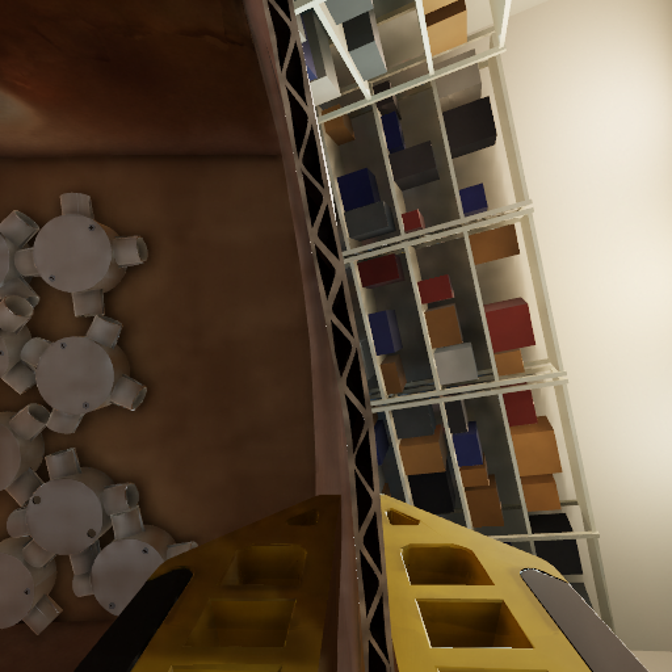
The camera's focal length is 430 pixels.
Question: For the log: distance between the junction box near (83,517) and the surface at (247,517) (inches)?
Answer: 5.1 inches

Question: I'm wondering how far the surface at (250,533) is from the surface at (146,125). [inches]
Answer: 13.2 inches

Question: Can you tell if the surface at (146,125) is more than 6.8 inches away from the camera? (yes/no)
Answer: Yes

